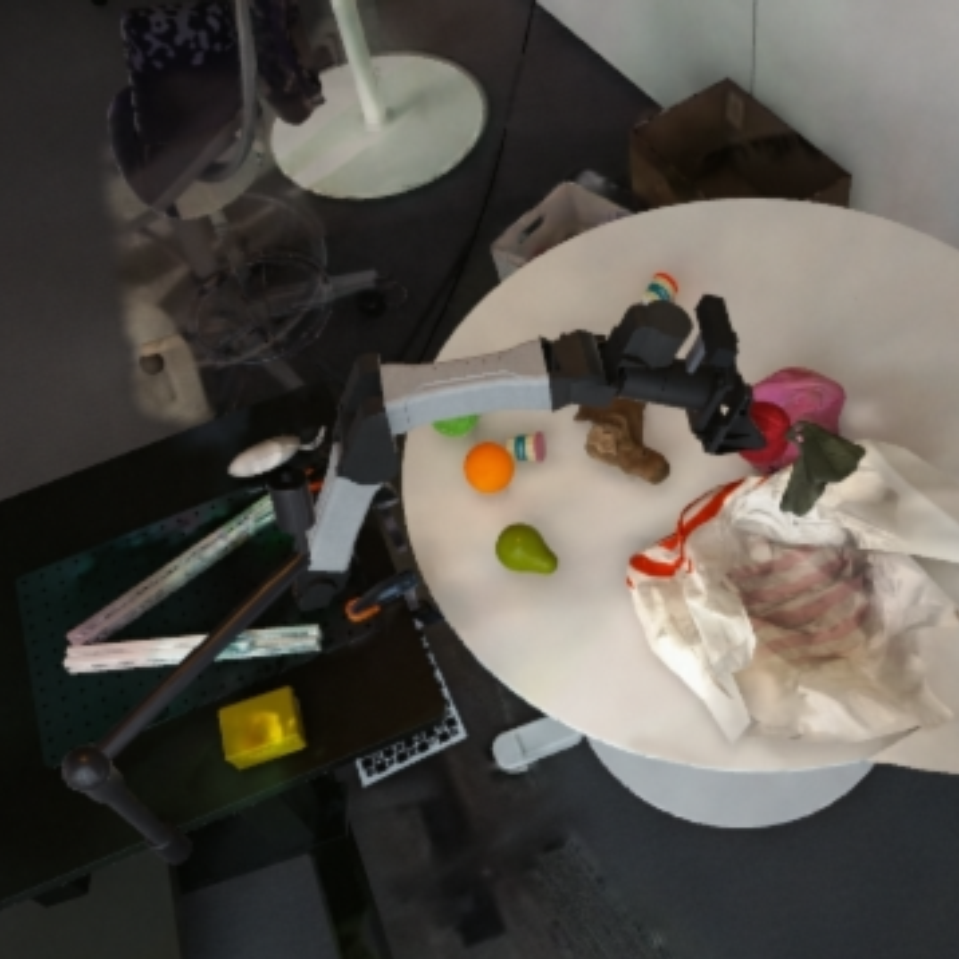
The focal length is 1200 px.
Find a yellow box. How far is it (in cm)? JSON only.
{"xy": [250, 732], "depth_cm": 147.0}
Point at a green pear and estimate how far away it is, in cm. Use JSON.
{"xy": [531, 558], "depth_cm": 161.6}
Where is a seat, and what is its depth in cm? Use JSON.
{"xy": [154, 175], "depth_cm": 234.4}
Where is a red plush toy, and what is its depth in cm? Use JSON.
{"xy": [842, 459], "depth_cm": 139.8}
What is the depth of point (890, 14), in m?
2.368
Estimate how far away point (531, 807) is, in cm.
228.3
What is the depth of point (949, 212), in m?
2.538
